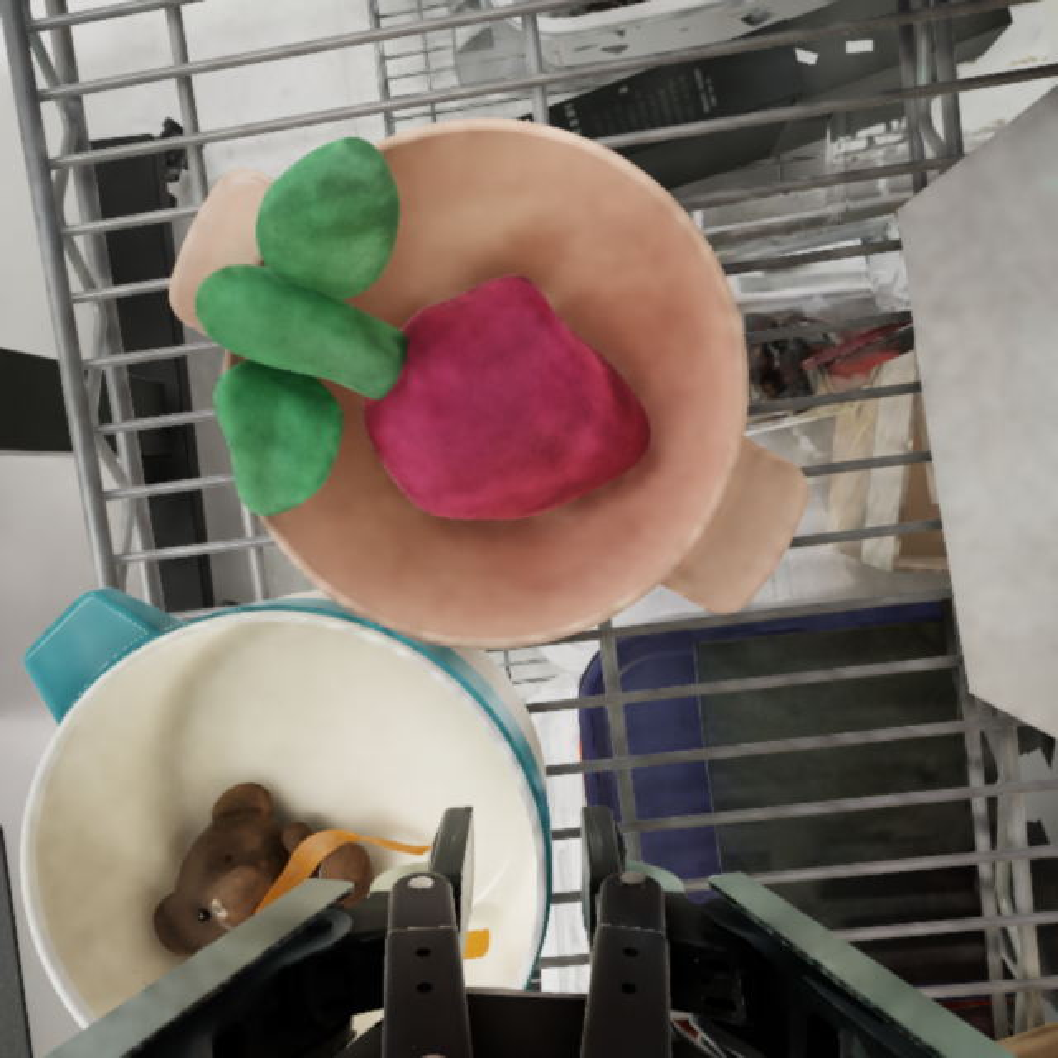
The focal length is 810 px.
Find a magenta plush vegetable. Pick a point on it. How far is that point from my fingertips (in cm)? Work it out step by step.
Where the fingertips would meet: pixel (527, 845), depth ≈ 20.5 cm
Magenta plush vegetable: pixel (519, 381), depth ≈ 18.5 cm
Ahead = object depth − fingertip depth = 18.5 − 20.5 = -2.0 cm
Right of the fingertips ≈ -0.2 cm
Down from the fingertips ≈ -11.4 cm
Total distance = √(ahead² + right² + down²) = √((-2.0)² + (-0.2)² + (-11.4)²) = 11.6 cm
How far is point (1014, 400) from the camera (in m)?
0.18
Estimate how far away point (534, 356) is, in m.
0.19
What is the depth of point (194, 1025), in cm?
12.3
